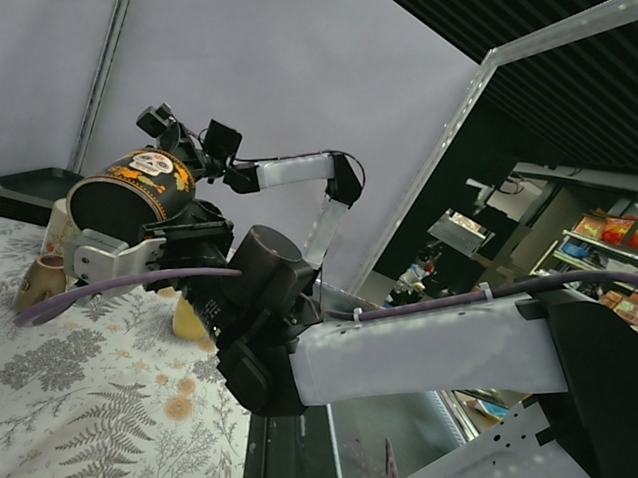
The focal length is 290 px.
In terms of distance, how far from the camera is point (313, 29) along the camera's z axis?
0.904 m

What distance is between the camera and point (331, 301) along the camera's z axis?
1035 millimetres

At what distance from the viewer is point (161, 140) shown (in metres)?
0.548

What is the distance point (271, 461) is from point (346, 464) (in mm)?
137

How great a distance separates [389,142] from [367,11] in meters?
0.400

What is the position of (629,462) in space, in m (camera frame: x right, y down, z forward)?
(0.155, 0.112, 0.145)

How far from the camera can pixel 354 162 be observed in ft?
3.455

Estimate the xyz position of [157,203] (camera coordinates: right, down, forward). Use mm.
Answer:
(-181, -39, 327)

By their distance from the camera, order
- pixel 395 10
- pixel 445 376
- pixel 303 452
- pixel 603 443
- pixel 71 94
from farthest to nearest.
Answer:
1. pixel 395 10
2. pixel 71 94
3. pixel 303 452
4. pixel 445 376
5. pixel 603 443

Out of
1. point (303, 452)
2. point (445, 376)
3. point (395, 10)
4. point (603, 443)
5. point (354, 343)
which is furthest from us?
point (395, 10)

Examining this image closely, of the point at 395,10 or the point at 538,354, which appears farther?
the point at 395,10

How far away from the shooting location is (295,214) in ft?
3.585

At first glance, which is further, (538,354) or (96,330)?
(96,330)

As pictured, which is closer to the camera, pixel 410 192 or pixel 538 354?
pixel 538 354

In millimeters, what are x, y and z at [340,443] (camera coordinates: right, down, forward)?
(39, 368, 524)

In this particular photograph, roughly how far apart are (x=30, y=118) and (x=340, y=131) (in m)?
0.844

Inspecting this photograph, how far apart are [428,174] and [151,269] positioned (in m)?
0.994

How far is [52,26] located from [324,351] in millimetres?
949

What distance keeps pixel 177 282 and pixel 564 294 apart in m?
0.312

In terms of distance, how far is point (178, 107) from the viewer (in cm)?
93.5

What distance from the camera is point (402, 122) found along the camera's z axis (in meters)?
1.025

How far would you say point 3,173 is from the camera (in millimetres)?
717

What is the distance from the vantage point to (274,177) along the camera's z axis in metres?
0.667
